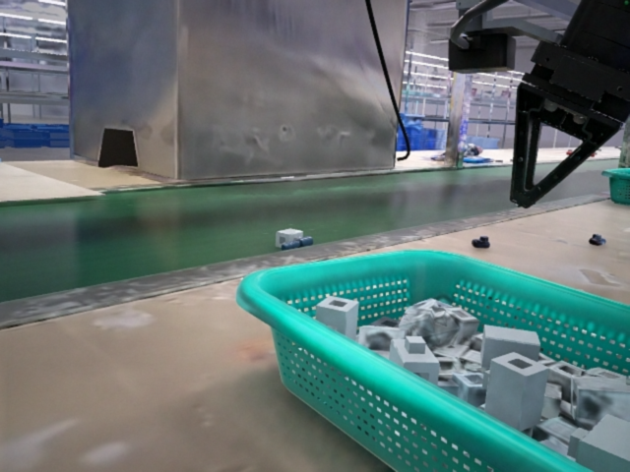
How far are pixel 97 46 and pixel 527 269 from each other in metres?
0.894

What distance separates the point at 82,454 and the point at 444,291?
0.215 meters

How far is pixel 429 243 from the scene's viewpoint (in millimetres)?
637

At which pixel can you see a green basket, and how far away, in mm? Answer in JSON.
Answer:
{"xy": [512, 451], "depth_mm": 153}

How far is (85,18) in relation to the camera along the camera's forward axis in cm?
110.6

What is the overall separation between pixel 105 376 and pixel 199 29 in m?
0.750

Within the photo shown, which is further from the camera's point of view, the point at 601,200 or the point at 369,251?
the point at 601,200

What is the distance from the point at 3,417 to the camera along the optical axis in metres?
0.253

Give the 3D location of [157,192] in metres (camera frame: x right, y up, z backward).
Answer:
(-0.242, 0.067, -0.888)

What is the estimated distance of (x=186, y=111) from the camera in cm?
93.7

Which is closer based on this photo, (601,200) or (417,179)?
(601,200)

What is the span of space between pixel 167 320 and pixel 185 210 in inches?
15.82

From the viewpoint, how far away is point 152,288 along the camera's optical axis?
1.388ft

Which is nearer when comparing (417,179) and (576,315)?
(576,315)

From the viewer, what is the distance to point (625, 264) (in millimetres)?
600

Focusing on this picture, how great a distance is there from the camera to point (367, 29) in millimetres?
1208

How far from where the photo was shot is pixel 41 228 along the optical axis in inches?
24.20

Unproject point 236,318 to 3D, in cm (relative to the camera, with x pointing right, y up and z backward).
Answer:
(-5.2, -5.4, -38.4)
